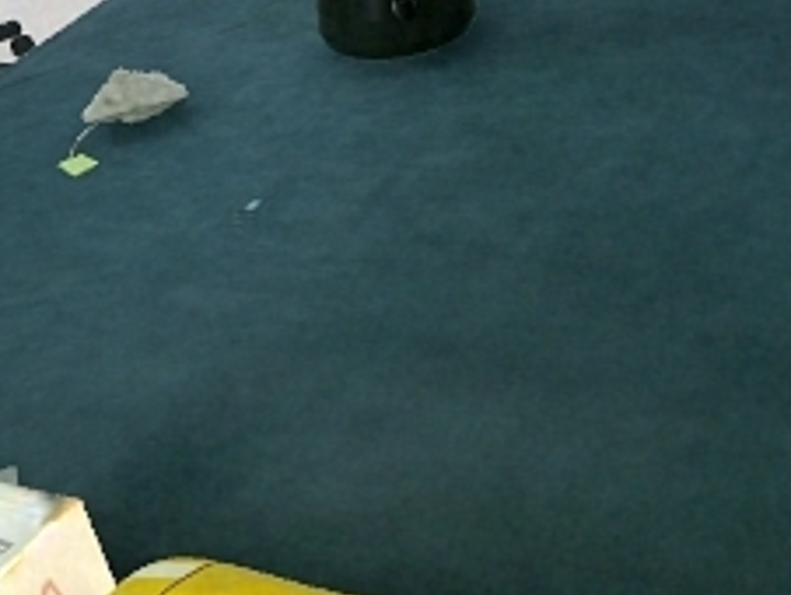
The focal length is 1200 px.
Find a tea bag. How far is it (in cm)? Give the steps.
Position in the image: (117, 99)
Endpoints: (91, 101), (184, 87)
Apparent size = sqrt((184 - 91)^2 + (101 - 87)^2) = 94 px
True size: about 4.9 cm
Distance = focal length * true size / apparent size = 1200 * 4.9 / 94 = 62.6 cm
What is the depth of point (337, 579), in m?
0.362
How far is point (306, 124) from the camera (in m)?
0.624
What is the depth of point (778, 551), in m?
0.346
